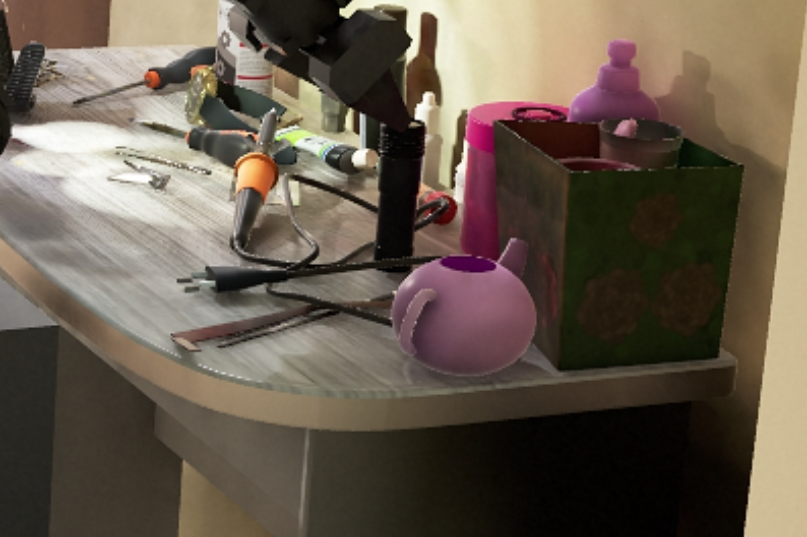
Q: The black power cord @ (222, 275) from the purple toy teapot @ (431, 324), distance?
A) 31 cm
B) 19 cm
C) 12 cm
D) 51 cm
A: B
Q: Not the length, the width: how wide is the purple toy teapot?
A) 34 cm
B) 17 cm
C) 9 cm
D) 66 cm
A: C
Q: What's the depth of the purple toy teapot in this frame?
A) 107 cm
B) 176 cm
C) 65 cm
D) 288 cm
A: B
